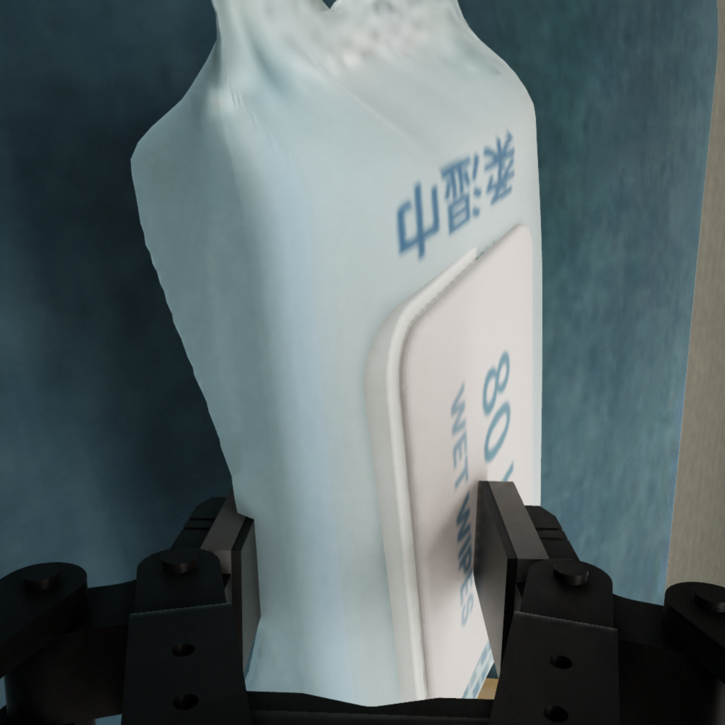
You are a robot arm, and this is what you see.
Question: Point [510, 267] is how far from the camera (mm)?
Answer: about 158 millimetres

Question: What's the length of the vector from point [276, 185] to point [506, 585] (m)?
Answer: about 0.070 metres

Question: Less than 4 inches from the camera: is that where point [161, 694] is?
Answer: yes

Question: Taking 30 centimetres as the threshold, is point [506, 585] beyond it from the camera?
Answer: no

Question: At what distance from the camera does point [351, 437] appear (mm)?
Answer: about 121 millimetres

